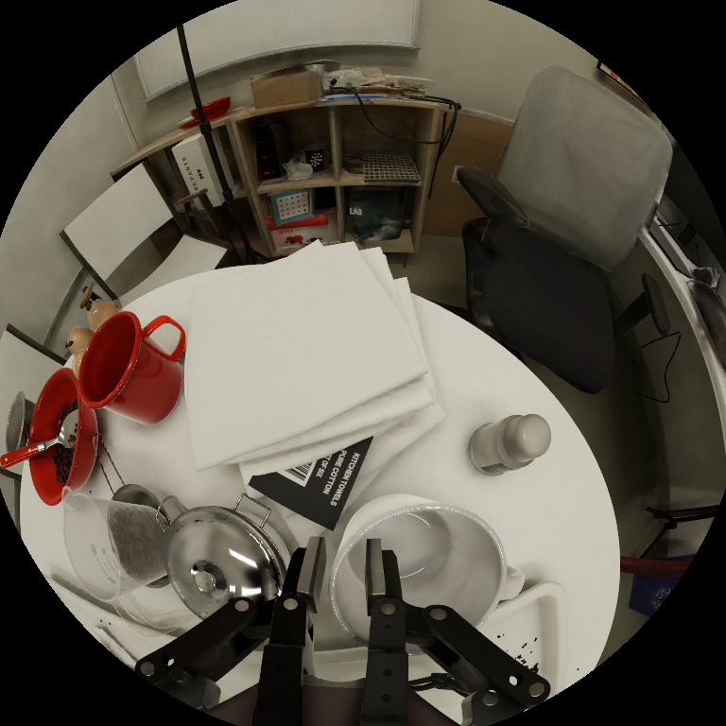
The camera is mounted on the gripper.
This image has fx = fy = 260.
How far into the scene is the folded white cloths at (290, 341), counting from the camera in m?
0.16 metres

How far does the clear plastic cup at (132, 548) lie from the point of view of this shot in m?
0.10 metres

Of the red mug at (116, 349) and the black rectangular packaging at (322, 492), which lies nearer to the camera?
The black rectangular packaging

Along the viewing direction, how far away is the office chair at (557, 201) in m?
0.57 metres

